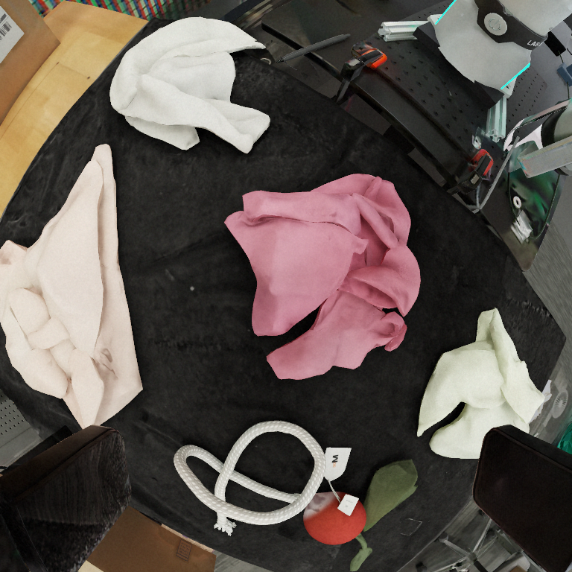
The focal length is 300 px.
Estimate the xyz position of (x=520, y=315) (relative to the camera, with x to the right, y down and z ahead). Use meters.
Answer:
(0.353, 0.044, 0.349)

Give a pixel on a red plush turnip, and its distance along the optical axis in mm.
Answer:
(389, 481), 298 mm

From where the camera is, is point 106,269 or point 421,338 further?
point 421,338

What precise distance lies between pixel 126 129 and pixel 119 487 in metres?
0.38

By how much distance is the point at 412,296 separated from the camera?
0.28 metres

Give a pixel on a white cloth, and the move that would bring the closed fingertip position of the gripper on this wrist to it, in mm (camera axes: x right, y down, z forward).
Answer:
(169, 89), offset (-120, -238, 166)

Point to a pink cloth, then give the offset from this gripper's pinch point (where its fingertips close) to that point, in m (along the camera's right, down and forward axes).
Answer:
(292, 275), offset (0.000, -0.052, 0.170)

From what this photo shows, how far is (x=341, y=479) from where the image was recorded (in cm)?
32.4

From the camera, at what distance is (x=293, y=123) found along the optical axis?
31.5 centimetres

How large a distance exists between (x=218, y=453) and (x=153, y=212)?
28.9 centimetres

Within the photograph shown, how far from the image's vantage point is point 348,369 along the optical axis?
323mm

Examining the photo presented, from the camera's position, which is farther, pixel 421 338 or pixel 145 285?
pixel 421 338

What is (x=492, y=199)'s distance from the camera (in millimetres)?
372

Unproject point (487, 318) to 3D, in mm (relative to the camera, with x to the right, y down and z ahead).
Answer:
(262, 42, 324)

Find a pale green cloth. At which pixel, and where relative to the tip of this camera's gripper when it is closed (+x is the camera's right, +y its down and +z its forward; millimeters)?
(494, 382), offset (255, 77, 227)

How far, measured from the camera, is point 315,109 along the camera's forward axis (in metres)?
0.32

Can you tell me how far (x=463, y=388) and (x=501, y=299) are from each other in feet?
0.48

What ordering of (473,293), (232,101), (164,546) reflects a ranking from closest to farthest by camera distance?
(232,101), (473,293), (164,546)

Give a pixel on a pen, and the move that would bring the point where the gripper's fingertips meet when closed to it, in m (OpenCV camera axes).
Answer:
(317, 46), offset (0.042, -0.400, 0.273)

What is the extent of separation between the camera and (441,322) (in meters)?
0.33

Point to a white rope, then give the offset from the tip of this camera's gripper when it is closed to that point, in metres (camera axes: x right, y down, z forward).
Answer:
(312, 445), offset (0.023, 0.128, 0.220)

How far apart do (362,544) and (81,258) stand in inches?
18.84

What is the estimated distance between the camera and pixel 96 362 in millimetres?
252
